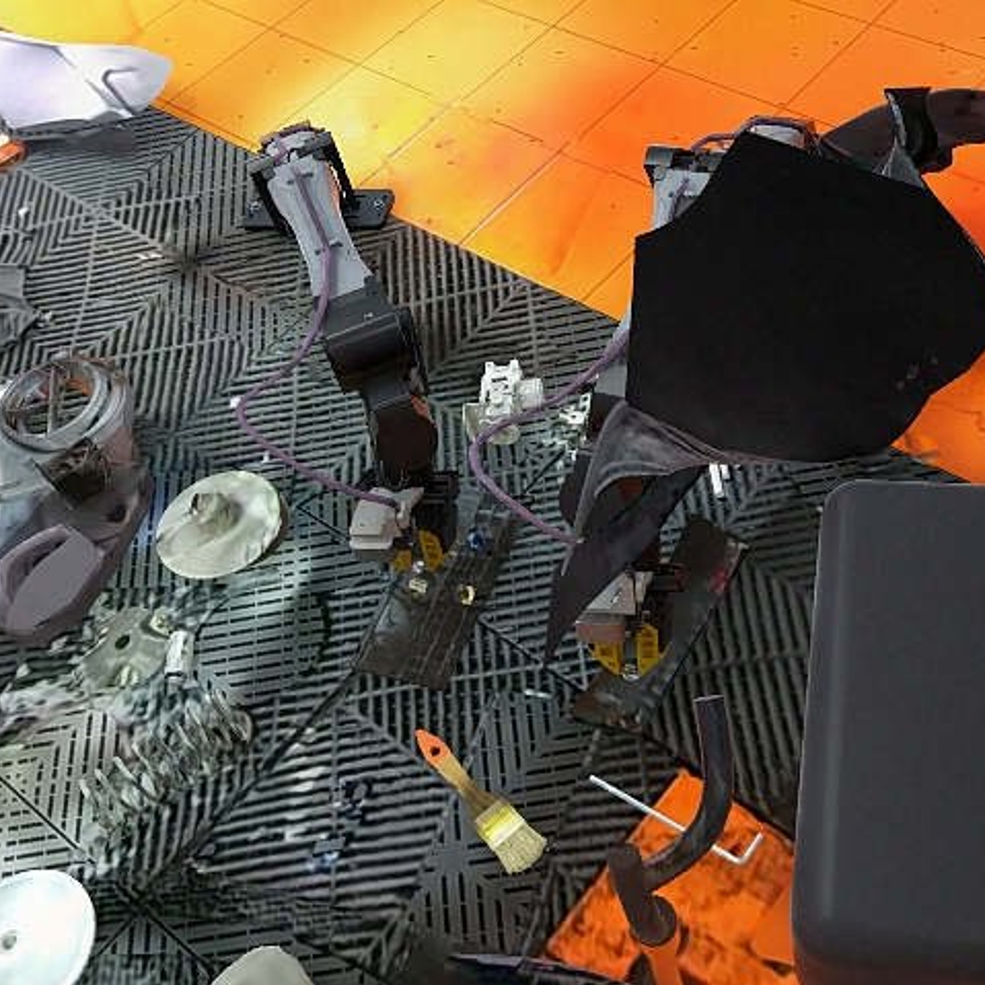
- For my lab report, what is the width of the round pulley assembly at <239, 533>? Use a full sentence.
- The round pulley assembly at <239, 533> is approximately 0.14 m in width.
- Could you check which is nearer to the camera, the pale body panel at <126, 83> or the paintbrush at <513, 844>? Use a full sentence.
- Between the pale body panel at <126, 83> and the paintbrush at <513, 844>, the one that comes first in depth is the paintbrush.
